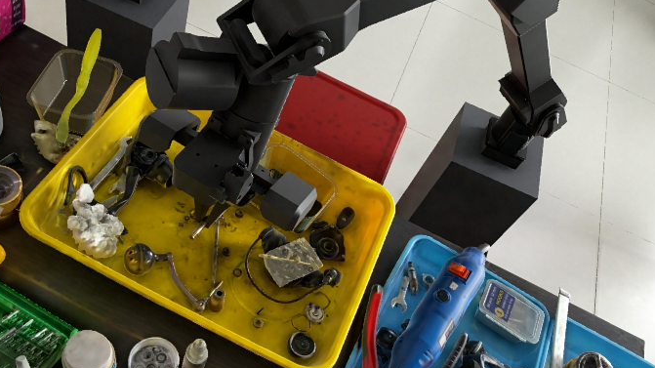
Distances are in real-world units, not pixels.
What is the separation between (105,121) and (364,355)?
1.322 feet

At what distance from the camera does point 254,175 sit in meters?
0.624

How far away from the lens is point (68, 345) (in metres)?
0.564

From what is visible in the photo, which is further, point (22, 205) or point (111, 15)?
point (111, 15)

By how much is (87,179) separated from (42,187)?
0.062m

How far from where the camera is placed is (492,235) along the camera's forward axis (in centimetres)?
102.9

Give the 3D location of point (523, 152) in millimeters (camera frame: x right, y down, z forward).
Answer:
(293, -46, 953)

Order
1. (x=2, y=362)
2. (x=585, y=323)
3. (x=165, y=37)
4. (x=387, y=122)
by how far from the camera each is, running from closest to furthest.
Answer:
(x=2, y=362), (x=585, y=323), (x=165, y=37), (x=387, y=122)

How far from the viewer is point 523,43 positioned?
0.712 m

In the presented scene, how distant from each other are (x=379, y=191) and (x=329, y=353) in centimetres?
23.3

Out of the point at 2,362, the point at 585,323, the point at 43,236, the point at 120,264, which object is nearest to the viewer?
the point at 2,362

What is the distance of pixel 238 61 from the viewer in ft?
1.726

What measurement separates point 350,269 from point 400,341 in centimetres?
12.4

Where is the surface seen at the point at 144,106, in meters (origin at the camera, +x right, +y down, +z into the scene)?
(-0.237, -0.100, 0.808)

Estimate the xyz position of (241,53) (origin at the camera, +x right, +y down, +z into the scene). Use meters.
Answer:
(-0.072, -0.110, 0.528)

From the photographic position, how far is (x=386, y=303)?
74.9 cm

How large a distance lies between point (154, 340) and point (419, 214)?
21.15 inches

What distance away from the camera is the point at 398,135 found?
1.183m

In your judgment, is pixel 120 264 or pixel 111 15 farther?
pixel 111 15

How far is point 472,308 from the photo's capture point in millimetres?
786

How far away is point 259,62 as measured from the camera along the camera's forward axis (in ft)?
1.709

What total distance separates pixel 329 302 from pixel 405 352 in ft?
0.386
